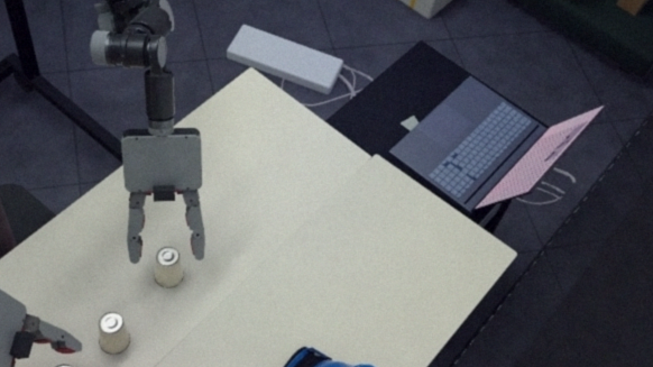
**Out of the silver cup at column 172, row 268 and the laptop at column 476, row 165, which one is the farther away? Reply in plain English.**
The laptop.

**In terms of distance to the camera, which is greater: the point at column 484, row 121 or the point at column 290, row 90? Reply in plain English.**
The point at column 290, row 90 sits farther back.

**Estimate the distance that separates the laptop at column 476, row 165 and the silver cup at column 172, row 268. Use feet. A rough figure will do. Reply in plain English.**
Estimated: 3 ft.

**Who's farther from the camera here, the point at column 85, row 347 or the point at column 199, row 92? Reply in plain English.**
The point at column 199, row 92, by depth.

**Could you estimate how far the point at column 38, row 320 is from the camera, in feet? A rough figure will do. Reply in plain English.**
I'd estimate 5 ft.

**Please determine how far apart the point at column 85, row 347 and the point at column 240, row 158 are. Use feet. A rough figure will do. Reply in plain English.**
Roughly 2 ft in a straight line.

